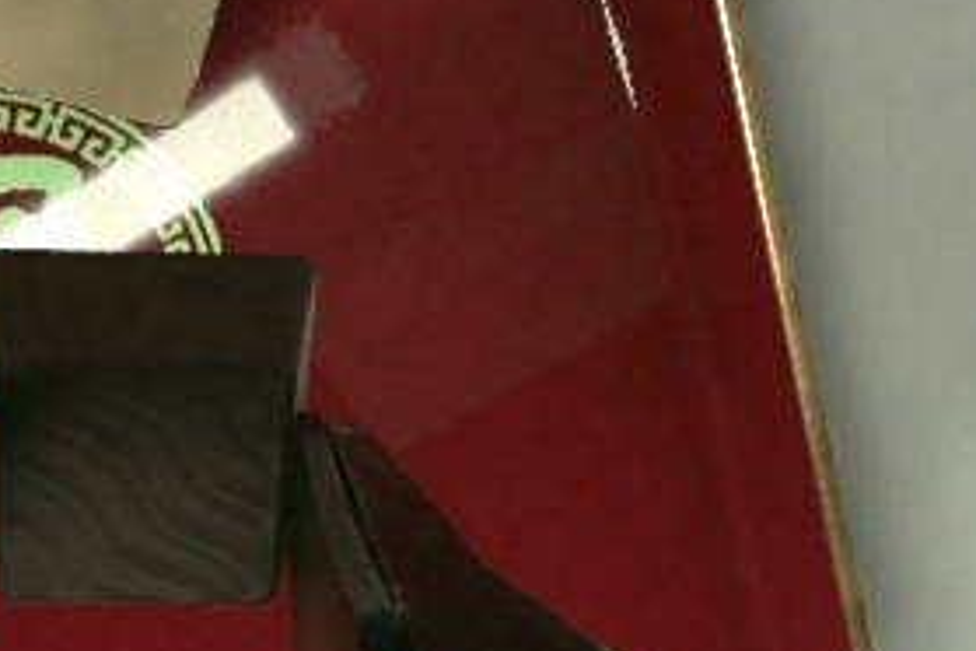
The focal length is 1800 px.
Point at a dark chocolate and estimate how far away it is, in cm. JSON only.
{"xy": [145, 372], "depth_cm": 13.6}
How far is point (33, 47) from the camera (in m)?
0.176
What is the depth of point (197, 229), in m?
0.202
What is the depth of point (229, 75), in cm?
19.3
